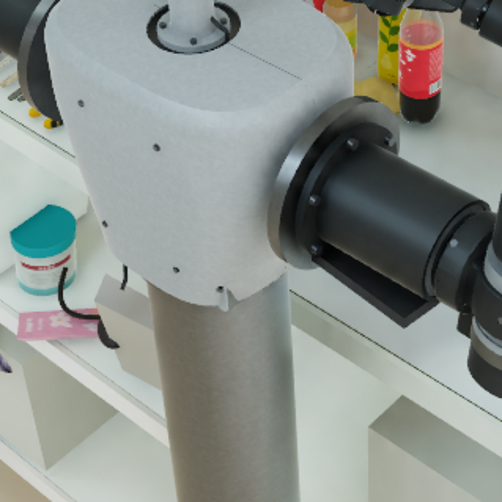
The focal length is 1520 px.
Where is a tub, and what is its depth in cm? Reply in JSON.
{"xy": [33, 236], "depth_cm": 259.1}
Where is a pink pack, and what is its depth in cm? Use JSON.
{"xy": [29, 323], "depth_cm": 255.4}
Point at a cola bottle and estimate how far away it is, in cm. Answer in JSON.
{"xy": [416, 32], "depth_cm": 201.7}
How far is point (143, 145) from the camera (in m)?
1.44
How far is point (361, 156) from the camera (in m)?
1.39
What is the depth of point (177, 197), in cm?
145.5
